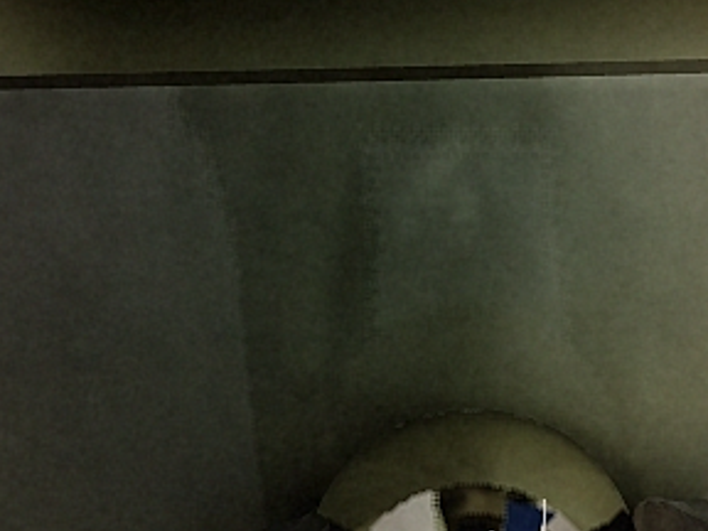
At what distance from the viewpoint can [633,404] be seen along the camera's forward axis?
88mm

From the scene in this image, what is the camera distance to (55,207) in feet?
0.27

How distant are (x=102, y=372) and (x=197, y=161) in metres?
0.02

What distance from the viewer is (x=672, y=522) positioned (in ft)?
0.25

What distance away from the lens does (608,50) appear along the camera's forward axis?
0.21m

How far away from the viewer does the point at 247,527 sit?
0.10 meters

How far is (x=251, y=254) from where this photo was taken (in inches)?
3.26

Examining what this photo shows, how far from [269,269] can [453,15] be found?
0.15 meters

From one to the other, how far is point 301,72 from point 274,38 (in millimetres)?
151

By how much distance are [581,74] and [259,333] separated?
2.8cm

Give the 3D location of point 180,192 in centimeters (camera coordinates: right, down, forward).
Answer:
(-1.1, -0.4, 8.1)

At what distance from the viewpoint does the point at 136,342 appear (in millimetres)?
88

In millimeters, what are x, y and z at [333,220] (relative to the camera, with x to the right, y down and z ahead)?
(-1, -3, 81)

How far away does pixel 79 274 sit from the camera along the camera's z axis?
8.5 cm

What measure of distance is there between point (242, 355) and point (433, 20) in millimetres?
150

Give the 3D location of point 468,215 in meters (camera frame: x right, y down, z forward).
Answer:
(0.007, -0.003, 0.080)

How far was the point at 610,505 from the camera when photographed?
0.09 meters

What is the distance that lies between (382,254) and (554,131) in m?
0.01
